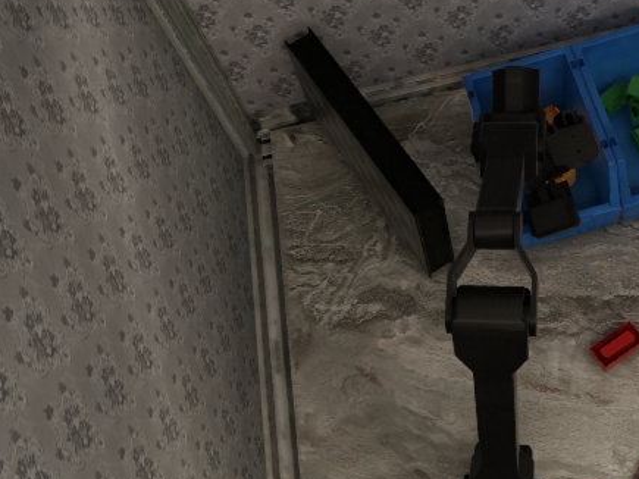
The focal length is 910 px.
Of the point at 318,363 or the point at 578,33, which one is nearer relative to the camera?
the point at 318,363

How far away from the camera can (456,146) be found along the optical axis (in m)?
1.35

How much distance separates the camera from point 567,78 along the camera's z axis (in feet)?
4.12

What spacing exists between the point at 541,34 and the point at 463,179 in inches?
10.41

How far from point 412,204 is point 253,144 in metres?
0.42

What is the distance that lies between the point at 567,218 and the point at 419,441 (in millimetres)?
342

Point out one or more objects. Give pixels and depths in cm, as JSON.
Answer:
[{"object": "long black channel", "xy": [315, 68], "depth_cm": 125.6}]

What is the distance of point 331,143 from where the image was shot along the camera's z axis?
55.40 inches

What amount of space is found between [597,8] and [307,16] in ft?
1.41

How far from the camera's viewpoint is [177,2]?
1201mm

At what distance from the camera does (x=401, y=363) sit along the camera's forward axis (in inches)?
47.97

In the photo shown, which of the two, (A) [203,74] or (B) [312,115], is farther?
(B) [312,115]

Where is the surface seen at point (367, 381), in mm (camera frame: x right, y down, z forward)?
(65, 191, 1219)

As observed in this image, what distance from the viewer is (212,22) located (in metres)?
1.29

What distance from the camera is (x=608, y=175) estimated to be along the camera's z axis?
1.15 meters

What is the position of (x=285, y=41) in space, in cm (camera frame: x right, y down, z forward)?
(-4.7, -27.8, 128.1)

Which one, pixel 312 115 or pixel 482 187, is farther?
pixel 312 115

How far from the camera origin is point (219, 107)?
1.38 meters
